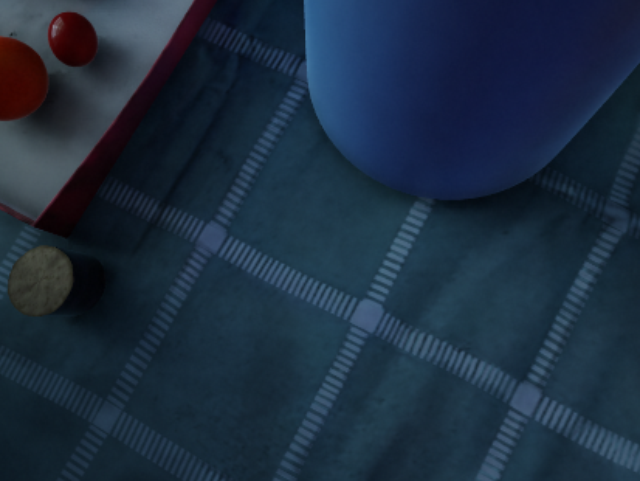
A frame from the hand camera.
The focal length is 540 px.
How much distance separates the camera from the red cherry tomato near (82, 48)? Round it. 0.29 m.
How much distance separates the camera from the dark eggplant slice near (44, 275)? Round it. 0.26 m.
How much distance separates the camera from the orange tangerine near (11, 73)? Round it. 0.27 m.
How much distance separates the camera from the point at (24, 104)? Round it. 0.28 m.
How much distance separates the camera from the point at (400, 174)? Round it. 0.25 m.
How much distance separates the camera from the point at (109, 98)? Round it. 0.30 m.
